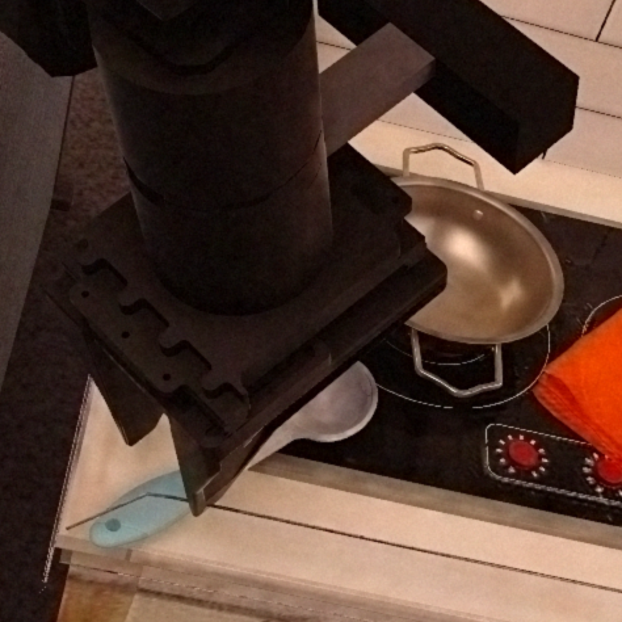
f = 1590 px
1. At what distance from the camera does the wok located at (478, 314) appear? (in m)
About 0.688 metres.
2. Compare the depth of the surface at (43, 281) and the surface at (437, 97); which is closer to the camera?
The surface at (437, 97).
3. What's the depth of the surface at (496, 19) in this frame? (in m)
Estimated at 0.487 metres.
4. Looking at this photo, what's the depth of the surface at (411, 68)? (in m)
Depth: 0.480 metres.
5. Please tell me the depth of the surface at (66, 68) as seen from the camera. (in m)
0.446 metres from the camera.
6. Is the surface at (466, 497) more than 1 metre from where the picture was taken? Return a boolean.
false
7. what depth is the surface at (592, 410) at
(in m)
0.659 metres.
